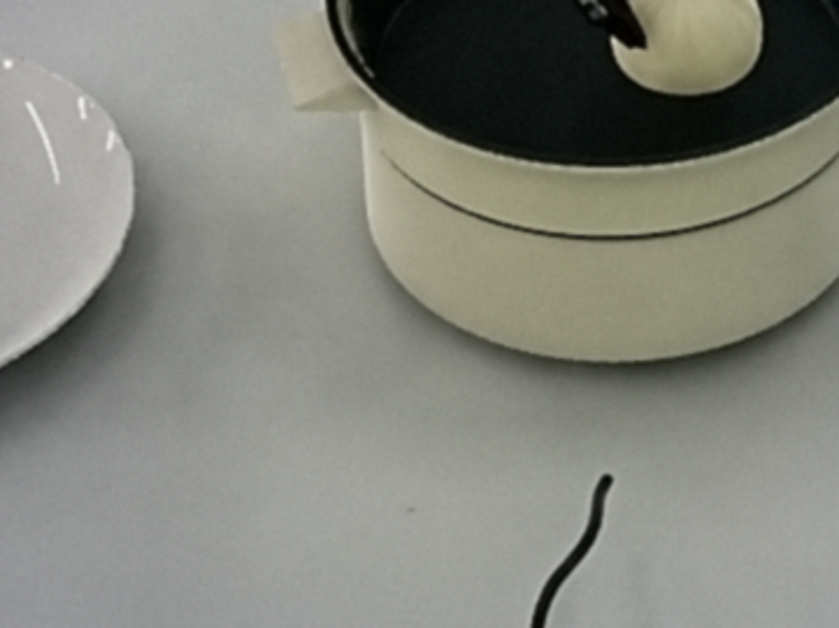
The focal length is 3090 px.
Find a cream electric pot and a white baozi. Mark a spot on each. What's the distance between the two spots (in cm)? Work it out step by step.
Cream electric pot: at (668, 319), depth ≈ 159.1 cm
White baozi: at (705, 12), depth ≈ 156.9 cm
Offset in the image plane ≈ 15.8 cm
Depth offset = 159.1 - 156.9 = 2.2 cm
Total distance = sqrt(offset in the image plane^2 + depth offset^2) = sqrt(15.8^2 + 2.2^2) = 16.0 cm
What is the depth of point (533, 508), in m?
1.54
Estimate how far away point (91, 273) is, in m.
1.65
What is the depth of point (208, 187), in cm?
174.2
